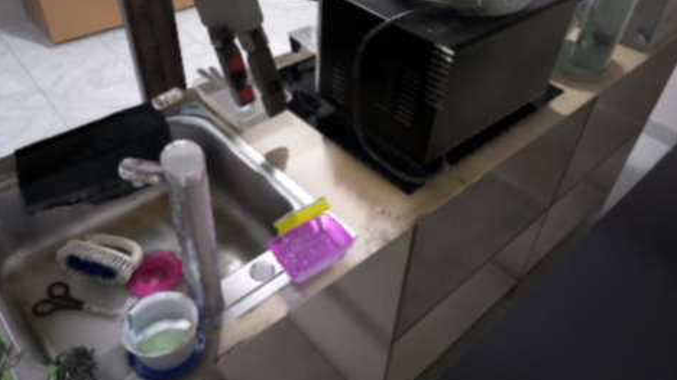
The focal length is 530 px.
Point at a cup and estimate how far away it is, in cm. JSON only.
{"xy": [161, 343], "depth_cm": 72.4}
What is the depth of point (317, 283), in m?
0.84
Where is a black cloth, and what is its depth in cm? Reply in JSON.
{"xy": [122, 132], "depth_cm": 110.4}
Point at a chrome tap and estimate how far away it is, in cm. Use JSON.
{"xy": [197, 270], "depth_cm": 70.4}
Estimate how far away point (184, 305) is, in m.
0.74
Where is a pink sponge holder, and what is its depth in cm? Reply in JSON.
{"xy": [305, 240], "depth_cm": 89.7}
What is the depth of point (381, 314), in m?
1.22
